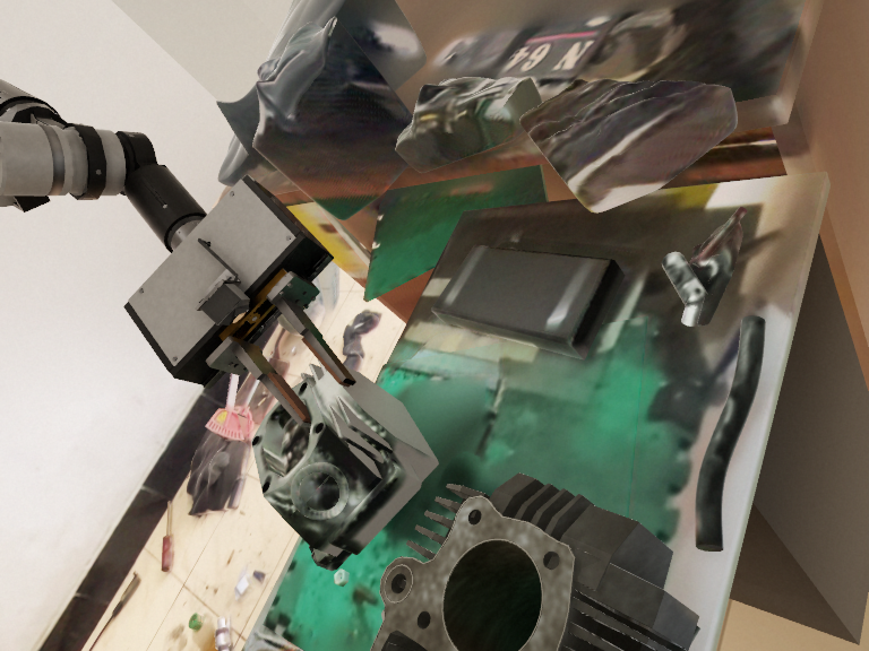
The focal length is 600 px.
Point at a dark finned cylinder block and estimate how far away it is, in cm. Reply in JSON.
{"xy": [565, 557], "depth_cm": 27.4}
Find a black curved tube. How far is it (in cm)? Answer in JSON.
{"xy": [737, 404], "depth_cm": 35.5}
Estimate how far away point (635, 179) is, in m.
0.364
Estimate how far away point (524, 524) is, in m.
0.295
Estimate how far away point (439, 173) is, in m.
0.575
